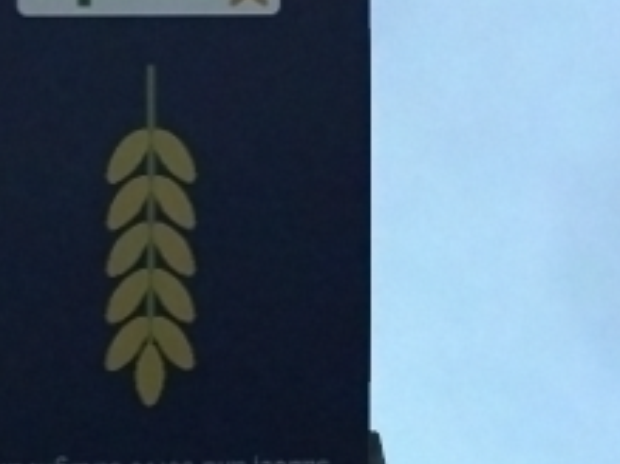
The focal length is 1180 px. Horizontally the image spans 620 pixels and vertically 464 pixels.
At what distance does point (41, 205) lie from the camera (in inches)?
4.29

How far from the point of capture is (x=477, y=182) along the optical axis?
1.113ft

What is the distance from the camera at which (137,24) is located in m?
0.110

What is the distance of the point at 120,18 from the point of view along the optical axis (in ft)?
0.361

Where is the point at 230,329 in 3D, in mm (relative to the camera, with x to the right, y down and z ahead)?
(-8, 9, 113)

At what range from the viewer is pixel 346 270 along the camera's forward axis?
115 mm

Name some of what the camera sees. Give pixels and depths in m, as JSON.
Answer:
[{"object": "open dark blue box", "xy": [222, 301], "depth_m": 0.113}]

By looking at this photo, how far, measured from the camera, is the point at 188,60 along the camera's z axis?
0.111 m

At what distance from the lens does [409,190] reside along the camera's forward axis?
1.096 ft

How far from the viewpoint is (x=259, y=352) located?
0.113 m

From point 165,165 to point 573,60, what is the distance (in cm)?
24.0

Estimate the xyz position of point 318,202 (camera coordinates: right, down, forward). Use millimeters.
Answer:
(1, -3, 114)
